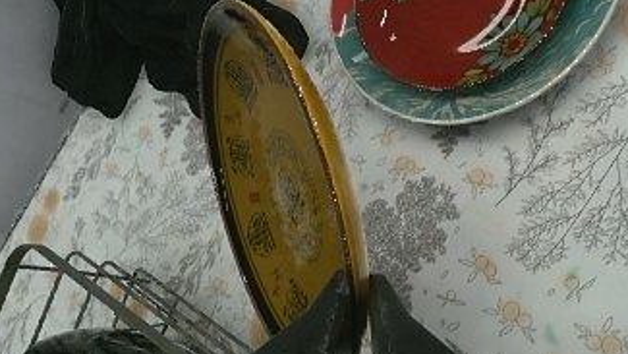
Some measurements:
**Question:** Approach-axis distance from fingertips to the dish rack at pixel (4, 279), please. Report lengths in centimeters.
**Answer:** 12.0 cm.

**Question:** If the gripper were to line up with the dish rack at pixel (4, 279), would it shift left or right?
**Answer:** Left.

